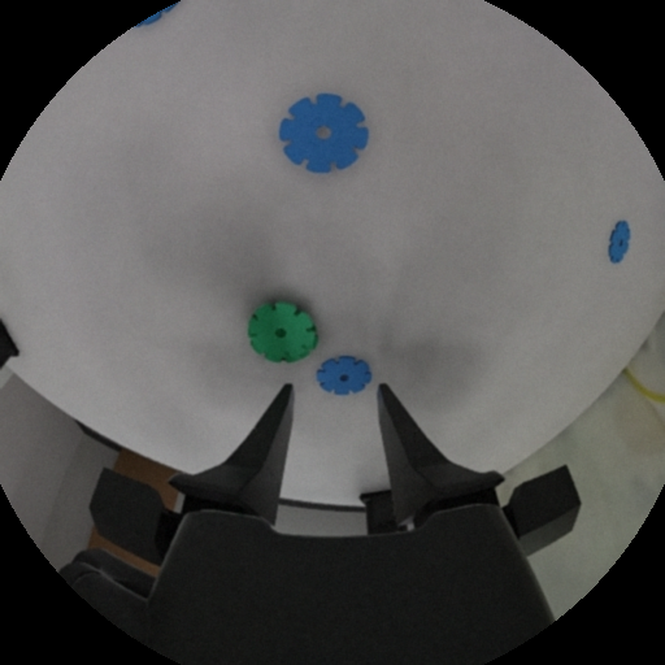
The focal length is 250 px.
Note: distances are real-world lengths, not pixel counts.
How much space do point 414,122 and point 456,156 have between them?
0.022 meters

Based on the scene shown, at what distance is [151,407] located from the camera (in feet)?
0.597

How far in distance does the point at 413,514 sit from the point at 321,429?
117 millimetres

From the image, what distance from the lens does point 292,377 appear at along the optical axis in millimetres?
152

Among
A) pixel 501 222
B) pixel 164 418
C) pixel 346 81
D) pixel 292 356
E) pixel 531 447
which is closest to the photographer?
pixel 346 81

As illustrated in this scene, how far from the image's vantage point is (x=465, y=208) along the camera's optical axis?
3.55 inches

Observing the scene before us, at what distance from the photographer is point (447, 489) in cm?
6.1

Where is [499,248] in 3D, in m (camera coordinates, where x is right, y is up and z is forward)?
(0.082, 0.041, 0.100)

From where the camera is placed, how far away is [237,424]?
188 mm

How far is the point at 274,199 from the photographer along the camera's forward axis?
90 mm

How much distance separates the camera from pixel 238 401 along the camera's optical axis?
169 mm

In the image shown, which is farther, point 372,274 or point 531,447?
point 531,447

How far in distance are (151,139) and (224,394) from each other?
16.1 cm

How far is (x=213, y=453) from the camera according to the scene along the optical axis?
0.230 m

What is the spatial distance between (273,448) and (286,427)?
2.0cm

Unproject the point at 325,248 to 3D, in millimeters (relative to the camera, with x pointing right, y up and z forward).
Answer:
(-3, 36, 104)

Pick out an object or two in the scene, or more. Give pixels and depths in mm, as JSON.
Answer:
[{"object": "blue notched disc", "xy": [298, 137], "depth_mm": 73}, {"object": "green notched disc", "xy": [296, 326], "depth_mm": 119}]

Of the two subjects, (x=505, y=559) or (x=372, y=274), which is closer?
(x=505, y=559)
